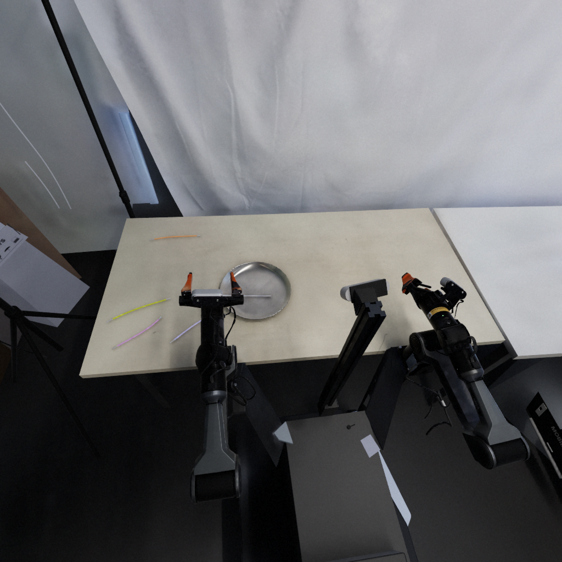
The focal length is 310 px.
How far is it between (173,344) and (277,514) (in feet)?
2.43

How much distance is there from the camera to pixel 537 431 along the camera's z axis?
54.95 inches

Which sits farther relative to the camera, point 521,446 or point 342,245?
point 342,245

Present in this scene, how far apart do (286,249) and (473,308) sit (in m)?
0.74

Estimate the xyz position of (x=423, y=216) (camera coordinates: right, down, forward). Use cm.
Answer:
(66.8, -30.2, 145.6)

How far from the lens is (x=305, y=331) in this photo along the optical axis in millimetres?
1060

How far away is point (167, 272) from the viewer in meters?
1.19

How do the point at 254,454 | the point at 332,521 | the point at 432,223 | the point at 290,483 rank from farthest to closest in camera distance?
the point at 432,223
the point at 254,454
the point at 290,483
the point at 332,521

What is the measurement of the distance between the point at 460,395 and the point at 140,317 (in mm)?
988

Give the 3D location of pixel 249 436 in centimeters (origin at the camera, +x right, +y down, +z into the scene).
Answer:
(-12.9, 64.6, 129.0)

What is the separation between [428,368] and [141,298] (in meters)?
0.97

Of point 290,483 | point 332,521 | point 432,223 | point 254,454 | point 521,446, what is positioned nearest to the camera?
point 521,446

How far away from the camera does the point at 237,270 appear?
119.6cm

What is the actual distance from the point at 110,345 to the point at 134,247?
0.43 m

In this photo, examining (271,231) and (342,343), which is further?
(271,231)

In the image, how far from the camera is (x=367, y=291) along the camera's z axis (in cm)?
53.9

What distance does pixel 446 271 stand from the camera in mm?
1253

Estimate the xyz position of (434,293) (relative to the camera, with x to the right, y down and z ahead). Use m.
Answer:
(0.427, 0.034, 0.864)

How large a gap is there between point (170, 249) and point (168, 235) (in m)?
0.08

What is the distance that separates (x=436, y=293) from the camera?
2.858 ft

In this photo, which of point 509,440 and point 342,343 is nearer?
point 509,440

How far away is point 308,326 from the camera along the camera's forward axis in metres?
1.07

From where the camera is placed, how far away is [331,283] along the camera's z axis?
1.19m
